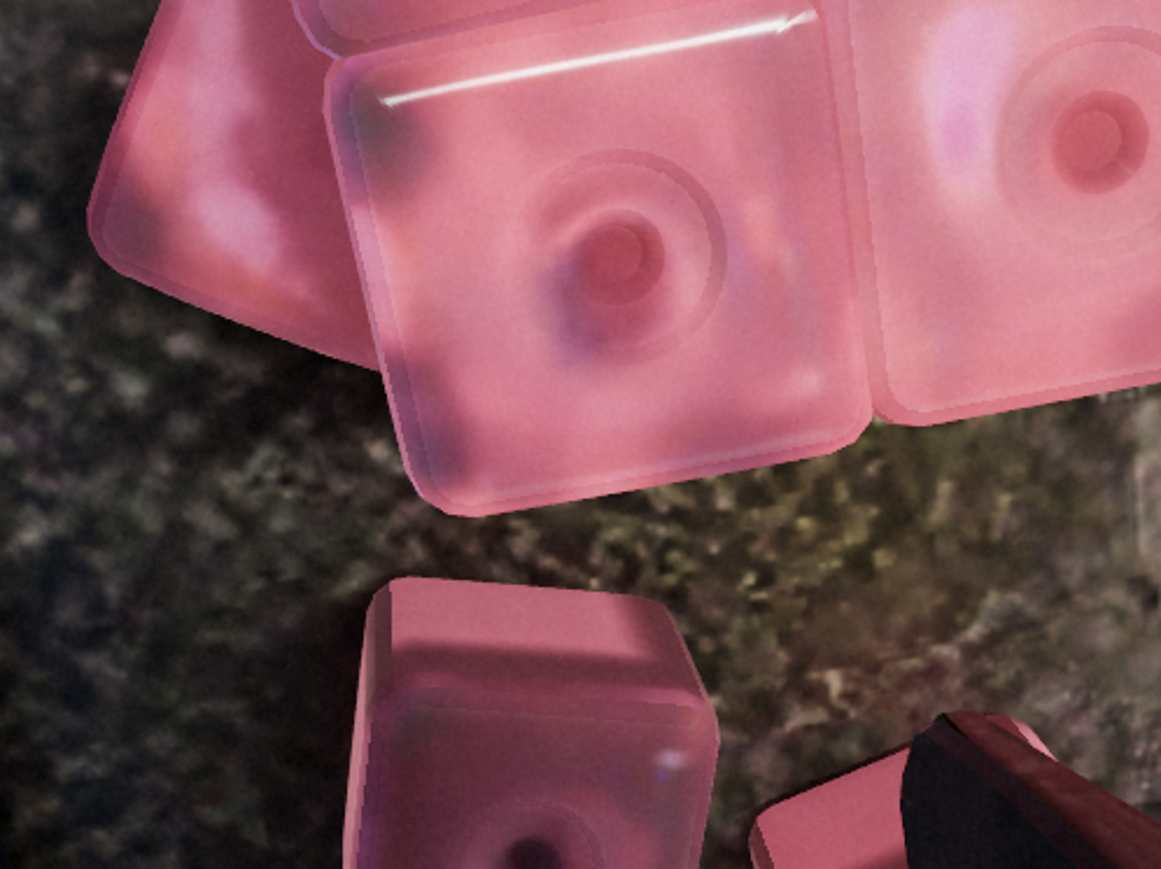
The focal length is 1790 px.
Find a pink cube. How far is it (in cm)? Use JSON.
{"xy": [532, 867], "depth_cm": 27.7}
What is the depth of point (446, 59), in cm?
18.7
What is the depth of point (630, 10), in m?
0.19
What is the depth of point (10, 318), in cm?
29.9
